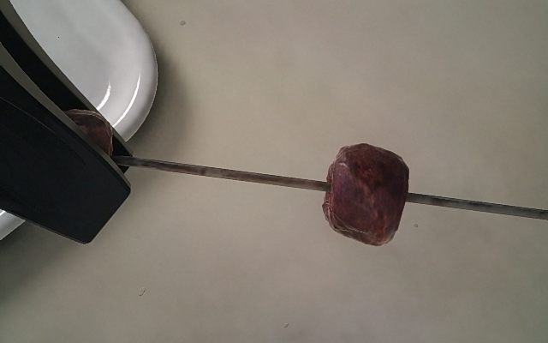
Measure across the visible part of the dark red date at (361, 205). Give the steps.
Physical size ≈ 2.7 cm
Edge pixels: (352, 239), (377, 146)
Size in the image = √((377 - 352)² + (239 - 146)²) = 96 px
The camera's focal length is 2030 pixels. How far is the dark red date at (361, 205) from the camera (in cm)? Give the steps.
Distance from the camera = focal length × physical size / size in the image = 2030 × 2.7 / 96 = 57.1 cm
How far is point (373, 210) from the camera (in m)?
0.552
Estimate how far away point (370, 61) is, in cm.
69.7
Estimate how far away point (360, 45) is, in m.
0.699
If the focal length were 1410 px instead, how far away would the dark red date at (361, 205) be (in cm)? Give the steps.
Distance from the camera = focal length × physical size / size in the image = 1410 × 2.7 / 96 = 39.7 cm
